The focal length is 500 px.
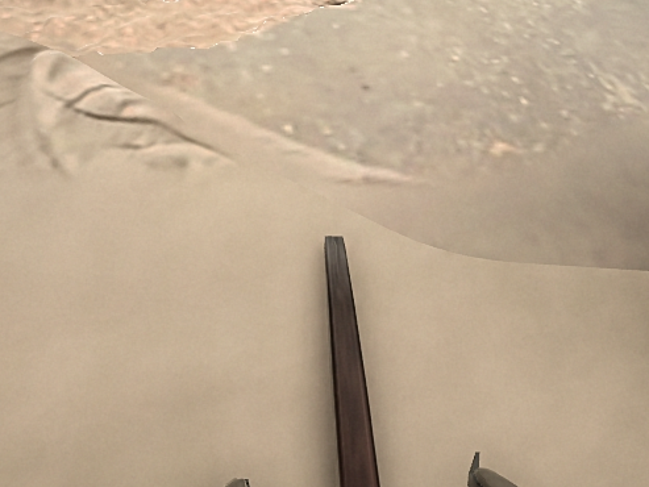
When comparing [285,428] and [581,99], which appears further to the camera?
[581,99]

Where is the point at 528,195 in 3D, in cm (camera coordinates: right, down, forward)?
(6.8, -1.6, 16.3)

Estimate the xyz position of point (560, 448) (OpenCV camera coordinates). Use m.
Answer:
(0.057, 0.050, 0.123)

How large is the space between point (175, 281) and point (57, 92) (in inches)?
3.13

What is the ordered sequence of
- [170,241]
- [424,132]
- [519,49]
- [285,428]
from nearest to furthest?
[285,428] → [170,241] → [424,132] → [519,49]

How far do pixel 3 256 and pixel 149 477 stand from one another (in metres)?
0.069

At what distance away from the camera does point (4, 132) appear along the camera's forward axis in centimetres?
14.8

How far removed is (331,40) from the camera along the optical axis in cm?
19.0

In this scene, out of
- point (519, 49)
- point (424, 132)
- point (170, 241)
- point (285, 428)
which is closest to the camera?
point (285, 428)

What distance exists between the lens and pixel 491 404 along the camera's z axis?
126 mm

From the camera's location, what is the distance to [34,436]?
11.0 cm

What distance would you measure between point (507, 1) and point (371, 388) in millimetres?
187

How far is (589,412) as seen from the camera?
0.421 feet

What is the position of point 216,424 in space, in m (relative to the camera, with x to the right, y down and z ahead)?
(-0.025, 0.041, 0.116)

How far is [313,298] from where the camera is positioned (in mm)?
134

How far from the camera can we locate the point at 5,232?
13.2cm

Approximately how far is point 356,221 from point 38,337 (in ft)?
0.289

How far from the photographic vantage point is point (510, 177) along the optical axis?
166mm

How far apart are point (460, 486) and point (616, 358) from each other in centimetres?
5.8

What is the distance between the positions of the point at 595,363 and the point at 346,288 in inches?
2.77

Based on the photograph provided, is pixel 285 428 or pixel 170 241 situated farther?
pixel 170 241

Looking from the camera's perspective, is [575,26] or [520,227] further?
[575,26]

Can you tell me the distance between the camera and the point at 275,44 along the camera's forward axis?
185mm
